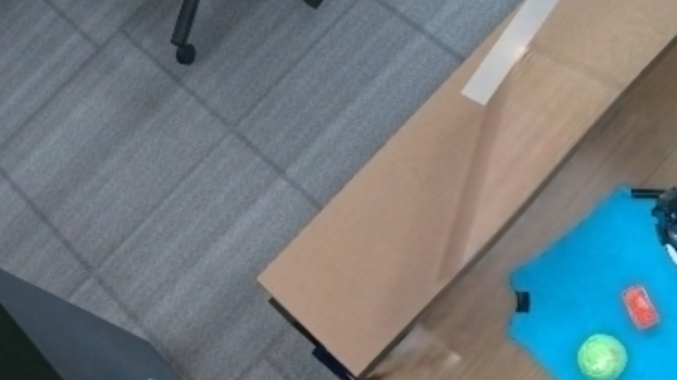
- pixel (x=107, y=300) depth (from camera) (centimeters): 230
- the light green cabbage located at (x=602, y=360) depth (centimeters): 116
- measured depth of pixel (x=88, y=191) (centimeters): 245
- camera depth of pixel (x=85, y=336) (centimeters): 178
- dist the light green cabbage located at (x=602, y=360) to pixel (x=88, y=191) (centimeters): 163
